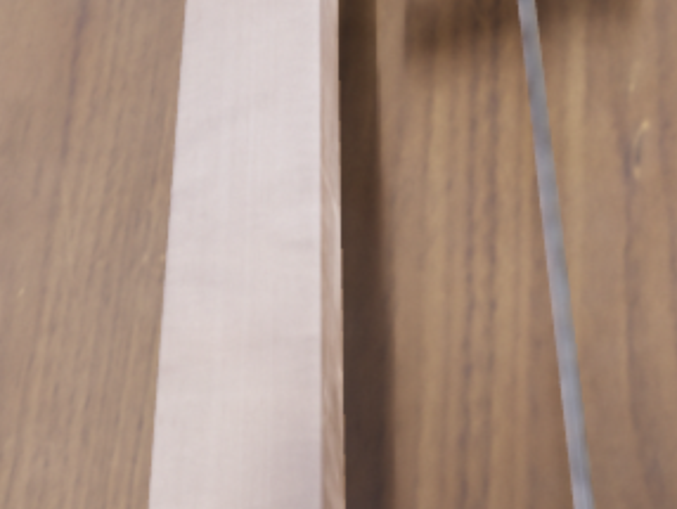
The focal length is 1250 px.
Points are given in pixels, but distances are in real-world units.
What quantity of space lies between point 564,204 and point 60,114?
14.1 cm

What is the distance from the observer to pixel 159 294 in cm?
29.3

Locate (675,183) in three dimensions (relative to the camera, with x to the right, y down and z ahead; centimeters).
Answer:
(6.9, -1.4, 26.1)

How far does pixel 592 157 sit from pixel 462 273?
0.037 m

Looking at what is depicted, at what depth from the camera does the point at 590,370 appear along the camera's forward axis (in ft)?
0.811

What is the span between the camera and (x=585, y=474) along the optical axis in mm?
167

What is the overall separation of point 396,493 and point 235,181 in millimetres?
79

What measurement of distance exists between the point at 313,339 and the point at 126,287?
0.124 metres

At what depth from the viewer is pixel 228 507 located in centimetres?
17.2

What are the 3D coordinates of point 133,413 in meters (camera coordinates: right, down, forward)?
(-0.047, 0.036, 0.280)

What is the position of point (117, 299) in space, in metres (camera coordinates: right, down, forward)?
(-0.053, 0.011, 0.297)

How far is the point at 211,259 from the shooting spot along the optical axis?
19.8 cm

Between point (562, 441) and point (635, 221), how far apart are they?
50mm

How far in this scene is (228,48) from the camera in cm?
22.3

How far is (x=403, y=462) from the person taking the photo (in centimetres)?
25.1

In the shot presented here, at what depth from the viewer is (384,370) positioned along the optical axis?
0.862 ft

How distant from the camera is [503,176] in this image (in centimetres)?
27.6
